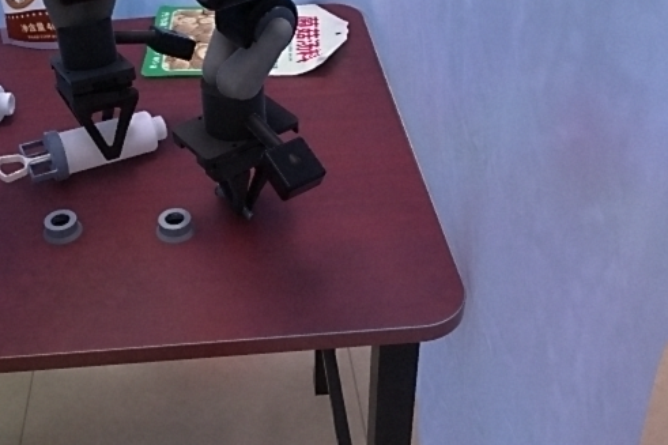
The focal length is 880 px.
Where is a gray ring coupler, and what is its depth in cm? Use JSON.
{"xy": [185, 232], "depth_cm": 82.9}
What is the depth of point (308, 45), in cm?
111.8
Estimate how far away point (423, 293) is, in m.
0.756
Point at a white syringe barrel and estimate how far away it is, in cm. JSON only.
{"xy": [83, 157], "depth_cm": 90.3}
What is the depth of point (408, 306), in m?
0.744
